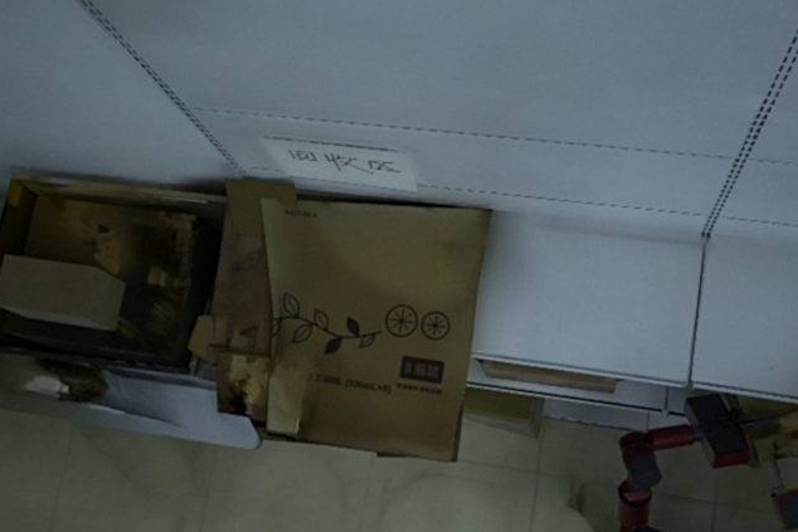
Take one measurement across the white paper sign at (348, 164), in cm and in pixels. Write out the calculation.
Physical size ≈ 26.3 cm
Endpoints: (273, 155), (412, 172)
Size in pixels = √((412 − 273)² + (172 − 155)²) = 140 px
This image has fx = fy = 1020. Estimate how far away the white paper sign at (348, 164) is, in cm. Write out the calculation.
Depth = focal length × physical size / size in pixels = 1020 × 26.3 / 140 = 191.6 cm
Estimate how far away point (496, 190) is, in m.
1.882
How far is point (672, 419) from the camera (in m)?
2.863
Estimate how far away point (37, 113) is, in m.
2.046
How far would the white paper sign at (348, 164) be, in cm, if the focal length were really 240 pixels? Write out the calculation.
Depth = focal length × physical size / size in pixels = 240 × 26.3 / 140 = 45.1 cm
